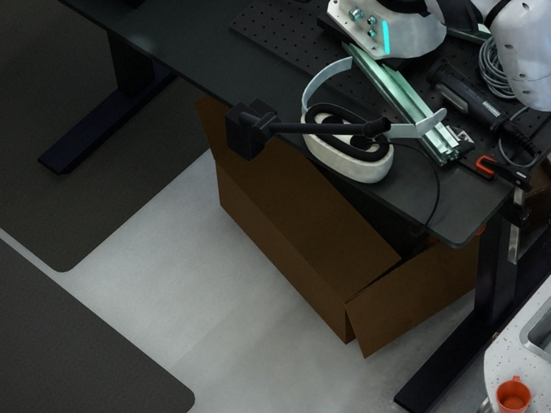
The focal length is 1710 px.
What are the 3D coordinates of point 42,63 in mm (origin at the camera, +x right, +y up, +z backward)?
(-560, 345, -4103)

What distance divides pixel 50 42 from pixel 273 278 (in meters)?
0.883

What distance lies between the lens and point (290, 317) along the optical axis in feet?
12.002

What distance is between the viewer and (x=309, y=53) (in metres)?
3.148

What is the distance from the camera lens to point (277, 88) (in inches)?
122.74

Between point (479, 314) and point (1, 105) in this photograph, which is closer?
point (479, 314)

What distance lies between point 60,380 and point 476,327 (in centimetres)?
88.1

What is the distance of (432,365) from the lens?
3.519 meters

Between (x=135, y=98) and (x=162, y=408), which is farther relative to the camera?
(x=135, y=98)

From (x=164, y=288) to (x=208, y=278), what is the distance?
0.098 metres

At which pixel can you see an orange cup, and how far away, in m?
(507,398), 2.875 m

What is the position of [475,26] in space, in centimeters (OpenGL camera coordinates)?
(29.6, 26.7, -253.1)

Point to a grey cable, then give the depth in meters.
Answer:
[487, 60], 3.064 meters

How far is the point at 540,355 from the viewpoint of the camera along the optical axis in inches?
115.07

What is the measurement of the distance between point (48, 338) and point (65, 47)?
821mm

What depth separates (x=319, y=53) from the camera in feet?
10.322

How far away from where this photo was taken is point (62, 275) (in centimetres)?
374.7

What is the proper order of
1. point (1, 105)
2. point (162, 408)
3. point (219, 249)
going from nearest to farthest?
1. point (162, 408)
2. point (219, 249)
3. point (1, 105)

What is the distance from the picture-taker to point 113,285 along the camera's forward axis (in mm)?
3725
